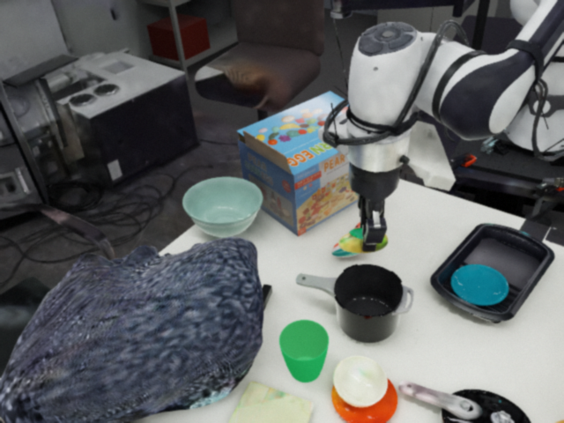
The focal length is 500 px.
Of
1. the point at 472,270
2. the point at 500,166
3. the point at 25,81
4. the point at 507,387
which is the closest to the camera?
the point at 507,387

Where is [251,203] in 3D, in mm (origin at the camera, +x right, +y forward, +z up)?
(-67, 1108, 19)

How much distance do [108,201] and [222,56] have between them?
0.923 metres

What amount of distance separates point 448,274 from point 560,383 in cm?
25.6

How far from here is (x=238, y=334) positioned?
72.3 centimetres

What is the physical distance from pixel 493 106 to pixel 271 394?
0.522 metres

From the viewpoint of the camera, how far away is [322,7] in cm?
227.9

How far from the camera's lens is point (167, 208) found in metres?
2.468

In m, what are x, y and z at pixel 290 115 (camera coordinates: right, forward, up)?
(0.019, 1.134, 0.219)

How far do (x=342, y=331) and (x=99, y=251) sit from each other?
5.436ft

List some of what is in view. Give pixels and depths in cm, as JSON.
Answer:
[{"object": "green yellow toy food", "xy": [352, 241], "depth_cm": 82.3}, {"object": "black tray", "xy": [493, 242], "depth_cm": 102.2}, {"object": "teal plate", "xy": [474, 290], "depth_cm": 92.0}, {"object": "black saucepan", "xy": [377, 294], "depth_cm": 91.6}, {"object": "chair", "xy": [281, 37], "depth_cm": 242.1}]

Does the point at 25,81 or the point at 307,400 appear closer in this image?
the point at 307,400

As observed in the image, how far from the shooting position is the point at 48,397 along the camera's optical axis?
67.2 cm

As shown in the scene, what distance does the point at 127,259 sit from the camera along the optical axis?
0.863 metres

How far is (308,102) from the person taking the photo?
3.853 feet

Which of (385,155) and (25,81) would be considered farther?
(25,81)

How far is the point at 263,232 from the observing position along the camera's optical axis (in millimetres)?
1098

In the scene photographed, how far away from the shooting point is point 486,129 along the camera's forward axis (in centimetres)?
60.3
